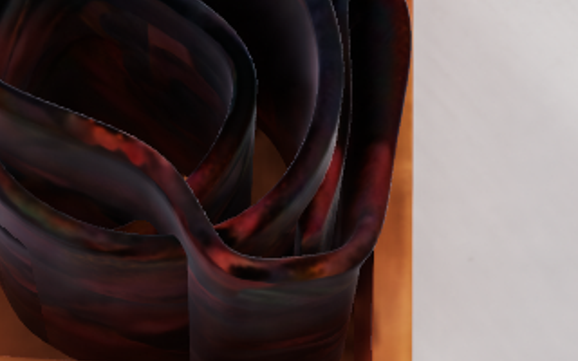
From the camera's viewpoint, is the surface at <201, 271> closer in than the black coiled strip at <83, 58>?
yes

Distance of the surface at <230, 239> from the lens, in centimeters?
27.4

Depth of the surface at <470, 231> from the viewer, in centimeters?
34.9

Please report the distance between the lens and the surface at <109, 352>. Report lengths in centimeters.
31.6

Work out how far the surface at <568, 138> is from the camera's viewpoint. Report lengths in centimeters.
35.9

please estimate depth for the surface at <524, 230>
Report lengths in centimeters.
35.0

